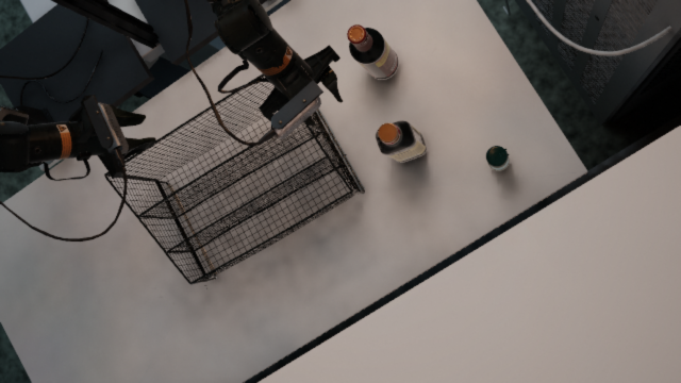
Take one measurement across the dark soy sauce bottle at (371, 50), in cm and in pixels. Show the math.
Real size ~ 5.9 cm
Edge pixels: (359, 63), (384, 39)
Apparent size = sqrt((384 - 359)**2 + (63 - 39)**2) = 35 px
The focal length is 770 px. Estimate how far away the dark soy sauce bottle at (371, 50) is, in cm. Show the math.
Depth = focal length * real size / apparent size = 770 * 5.9 / 35 = 129.8 cm
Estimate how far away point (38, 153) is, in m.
1.142
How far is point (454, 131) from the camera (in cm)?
145.5
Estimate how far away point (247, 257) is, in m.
1.491
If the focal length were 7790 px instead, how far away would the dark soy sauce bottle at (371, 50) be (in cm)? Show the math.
Depth = focal length * real size / apparent size = 7790 * 5.9 / 35 = 1313.2 cm
